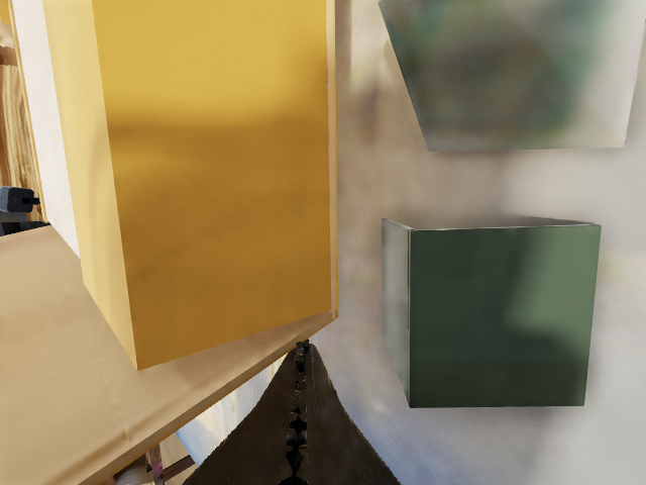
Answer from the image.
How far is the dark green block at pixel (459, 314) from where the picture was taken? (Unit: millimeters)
74
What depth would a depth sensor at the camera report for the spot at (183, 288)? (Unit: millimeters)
64
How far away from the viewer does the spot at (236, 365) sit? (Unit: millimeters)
75
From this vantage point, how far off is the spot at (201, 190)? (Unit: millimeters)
65
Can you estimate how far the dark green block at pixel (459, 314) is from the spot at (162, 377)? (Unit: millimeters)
74
